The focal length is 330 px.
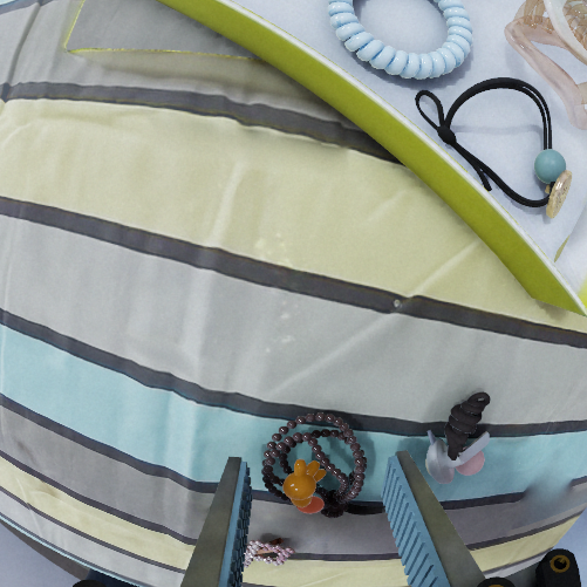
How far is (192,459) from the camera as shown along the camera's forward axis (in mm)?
129

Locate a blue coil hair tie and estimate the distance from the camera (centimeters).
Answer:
[383, 59], 8.5 centimeters

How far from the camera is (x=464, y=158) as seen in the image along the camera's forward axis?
0.329 feet

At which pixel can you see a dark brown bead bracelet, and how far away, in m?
(297, 482), 0.112 m

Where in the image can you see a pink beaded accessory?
(266, 547)

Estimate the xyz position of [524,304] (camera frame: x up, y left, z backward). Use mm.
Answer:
(-8, -101, -121)

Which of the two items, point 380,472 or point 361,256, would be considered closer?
point 361,256

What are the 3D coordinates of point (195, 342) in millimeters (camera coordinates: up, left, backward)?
(-19, 36, -119)

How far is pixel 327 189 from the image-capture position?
10.7 cm

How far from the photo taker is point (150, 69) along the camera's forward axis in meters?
0.094

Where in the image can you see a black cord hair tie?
(546, 169)

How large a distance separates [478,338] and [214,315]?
10.6cm

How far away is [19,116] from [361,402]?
19.0 cm

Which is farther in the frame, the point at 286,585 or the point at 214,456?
the point at 286,585

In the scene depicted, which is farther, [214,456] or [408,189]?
[214,456]

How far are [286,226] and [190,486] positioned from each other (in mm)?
126

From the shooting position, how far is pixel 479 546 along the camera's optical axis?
6.42 inches

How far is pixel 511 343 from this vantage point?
0.124 metres

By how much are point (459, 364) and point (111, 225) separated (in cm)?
14.9

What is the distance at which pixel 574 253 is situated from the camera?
0.337 ft

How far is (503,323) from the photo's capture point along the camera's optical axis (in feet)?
0.400
